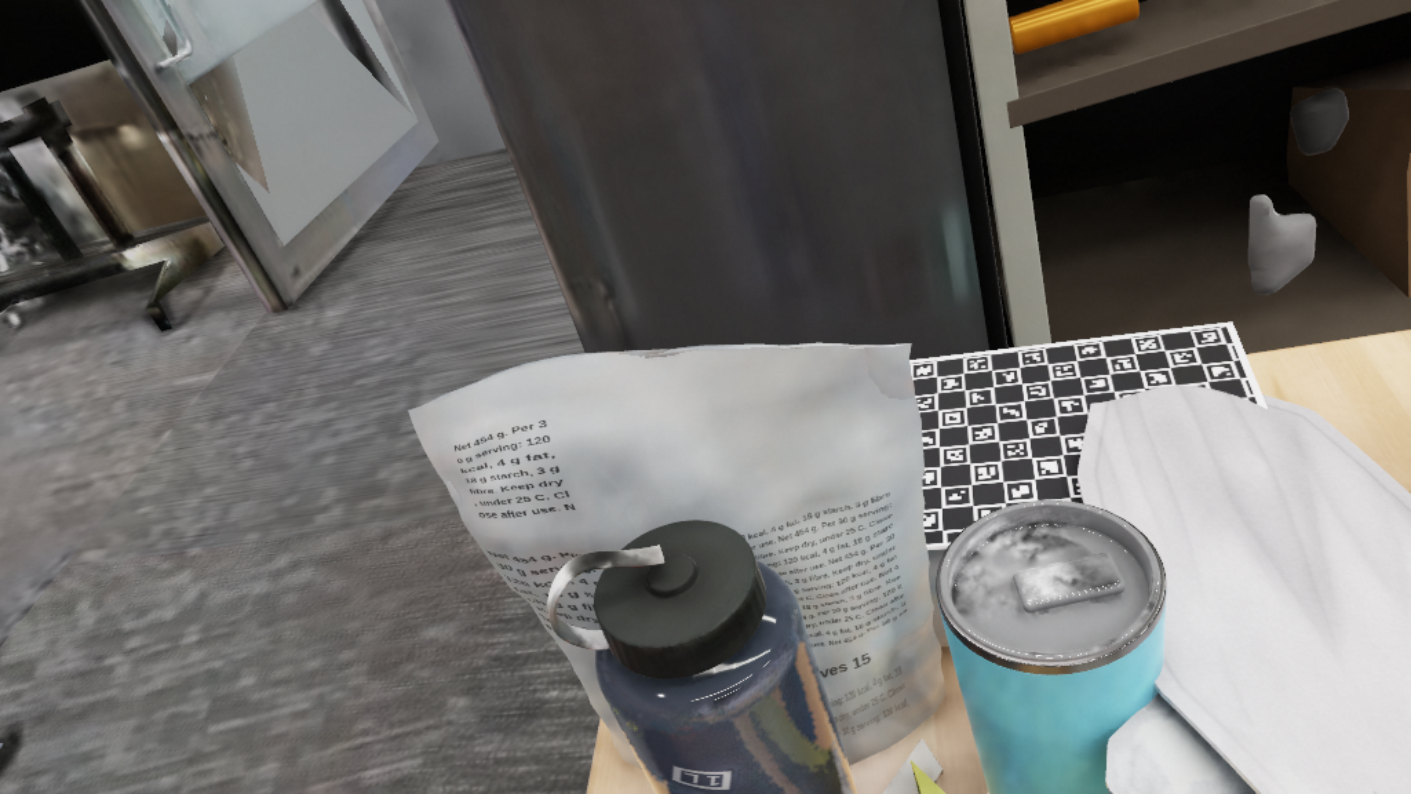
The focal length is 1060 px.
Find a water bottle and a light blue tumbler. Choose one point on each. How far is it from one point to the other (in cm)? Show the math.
Water bottle: pixel (755, 725), depth: about 43.1 cm
Light blue tumbler: pixel (1035, 630), depth: about 41.6 cm
Gap across the image: about 11.7 cm
Depth gap = 43.1 - 41.6 = 1.5 cm
Distance = sqrt(gap across the image^2 + depth gap^2) = sqrt(11.7^2 + 1.5^2) = 11.8 cm
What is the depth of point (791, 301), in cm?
103.7
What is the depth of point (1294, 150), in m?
1.28
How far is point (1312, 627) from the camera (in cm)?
45.2
